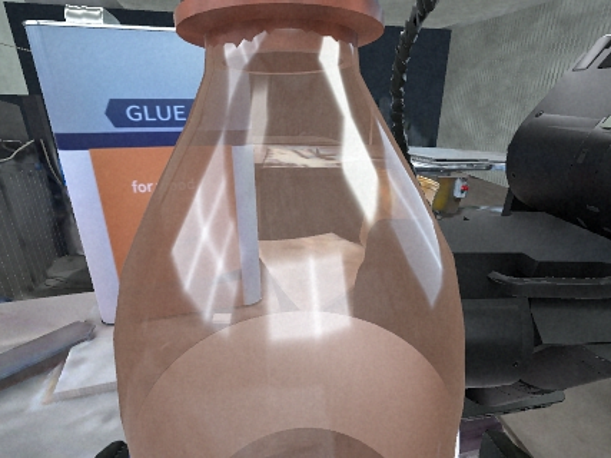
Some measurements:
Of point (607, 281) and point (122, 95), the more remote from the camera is point (122, 95).
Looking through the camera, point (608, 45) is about 0.138 m away.
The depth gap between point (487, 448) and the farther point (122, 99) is 0.215 m.
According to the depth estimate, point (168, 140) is 0.320 m from the camera.
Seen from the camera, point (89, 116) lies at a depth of 0.299 m.
